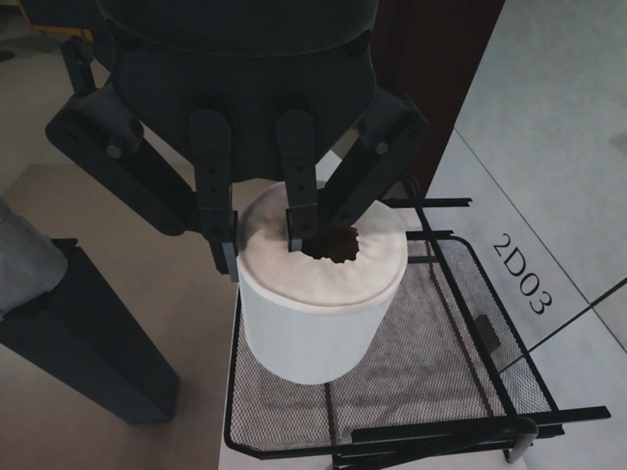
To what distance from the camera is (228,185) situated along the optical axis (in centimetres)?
11.7

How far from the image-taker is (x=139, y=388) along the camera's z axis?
33.70 inches

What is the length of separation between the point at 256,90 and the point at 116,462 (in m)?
1.329

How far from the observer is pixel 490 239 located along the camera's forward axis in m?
0.495

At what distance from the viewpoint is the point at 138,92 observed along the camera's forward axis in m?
0.095

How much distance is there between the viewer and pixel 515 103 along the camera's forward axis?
0.434 meters

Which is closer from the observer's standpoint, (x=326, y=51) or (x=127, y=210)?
(x=326, y=51)

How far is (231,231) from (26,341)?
711mm

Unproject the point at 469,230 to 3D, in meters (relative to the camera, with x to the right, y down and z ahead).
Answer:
(0.273, -0.008, 0.549)

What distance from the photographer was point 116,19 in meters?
0.070

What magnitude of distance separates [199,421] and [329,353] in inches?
45.28

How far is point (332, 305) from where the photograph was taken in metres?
0.141

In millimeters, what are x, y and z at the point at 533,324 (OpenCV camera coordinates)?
(290, 118, 415)

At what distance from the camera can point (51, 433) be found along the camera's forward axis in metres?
1.040

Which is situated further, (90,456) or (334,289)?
(90,456)

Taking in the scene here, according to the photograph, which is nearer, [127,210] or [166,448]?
[166,448]

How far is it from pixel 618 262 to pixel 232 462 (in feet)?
1.602
